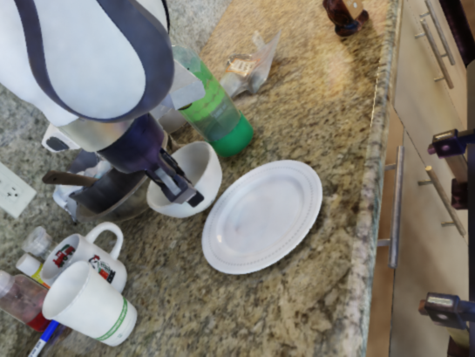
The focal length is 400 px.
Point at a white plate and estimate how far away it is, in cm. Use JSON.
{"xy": [268, 210], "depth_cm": 54.2}
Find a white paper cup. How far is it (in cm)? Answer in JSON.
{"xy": [110, 323], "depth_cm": 53.8}
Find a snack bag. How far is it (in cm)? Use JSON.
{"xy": [246, 75], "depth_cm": 85.9}
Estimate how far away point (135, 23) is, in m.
0.25
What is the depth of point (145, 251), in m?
0.68
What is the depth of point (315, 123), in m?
0.62
